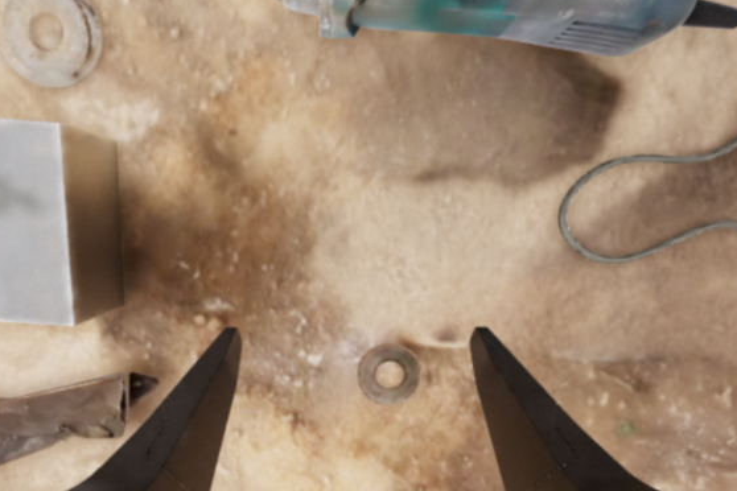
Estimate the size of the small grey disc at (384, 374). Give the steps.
True size: about 5.5 cm
Edges: (358, 374), (421, 374)
Size in the image = 421 - 358 = 63 px
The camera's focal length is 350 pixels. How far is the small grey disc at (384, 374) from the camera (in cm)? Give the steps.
Depth = focal length * true size / size in the image = 350 * 5.5 / 63 = 30.6 cm
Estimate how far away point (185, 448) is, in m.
0.094
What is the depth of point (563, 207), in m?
0.278
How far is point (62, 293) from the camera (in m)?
0.235
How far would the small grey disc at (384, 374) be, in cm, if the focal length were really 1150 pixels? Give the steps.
Depth = focal length * true size / size in the image = 1150 * 5.5 / 63 = 100.4 cm
